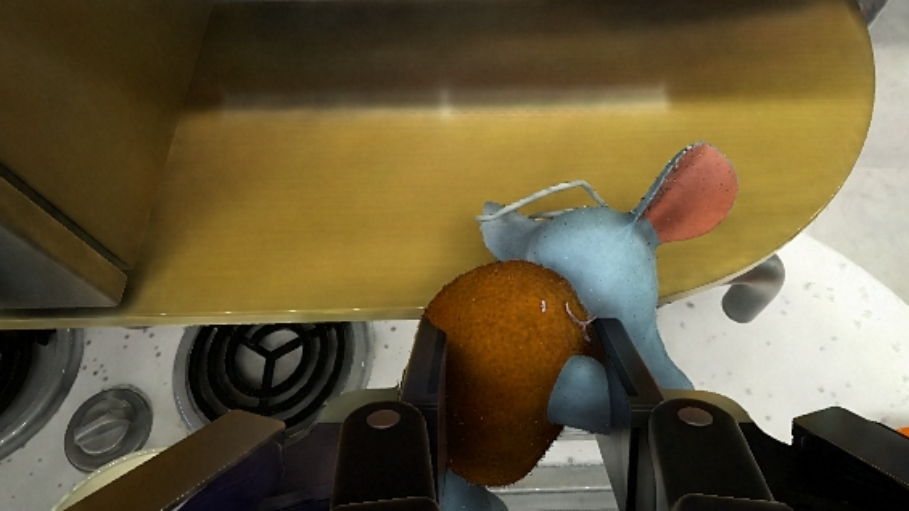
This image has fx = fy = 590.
Operator: distance from fingertips to the stove knob at (92, 437)? Reply in plain English.
Robot: About 37.4 centimetres from the stove knob at (92, 437).
